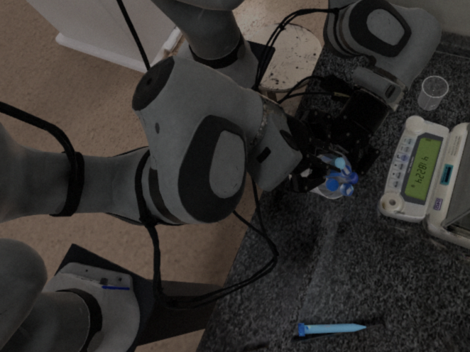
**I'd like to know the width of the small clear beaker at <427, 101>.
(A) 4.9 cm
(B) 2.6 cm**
(A) 4.9 cm

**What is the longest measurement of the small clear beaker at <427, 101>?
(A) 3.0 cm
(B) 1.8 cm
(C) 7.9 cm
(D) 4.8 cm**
(C) 7.9 cm

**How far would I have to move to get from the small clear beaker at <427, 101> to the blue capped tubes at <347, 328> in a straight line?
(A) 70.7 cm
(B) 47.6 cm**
(B) 47.6 cm

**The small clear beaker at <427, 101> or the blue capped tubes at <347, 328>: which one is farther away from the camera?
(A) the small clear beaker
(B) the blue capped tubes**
(A) the small clear beaker

